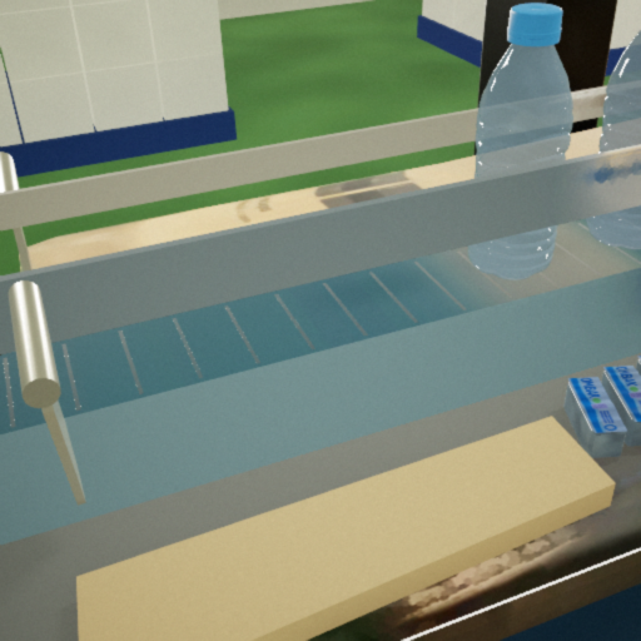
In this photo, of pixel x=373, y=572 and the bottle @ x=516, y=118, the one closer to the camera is pixel x=373, y=572.
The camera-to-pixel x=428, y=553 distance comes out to forty-five centimetres.
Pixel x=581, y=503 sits forty-nine centimetres from the camera.
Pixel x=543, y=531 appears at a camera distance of forty-eight centimetres.
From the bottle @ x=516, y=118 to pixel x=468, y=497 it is twenty-four centimetres.
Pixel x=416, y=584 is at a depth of forty-five centimetres.
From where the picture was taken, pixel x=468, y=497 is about forty-nine centimetres away.
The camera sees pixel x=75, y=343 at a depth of fifty-four centimetres.
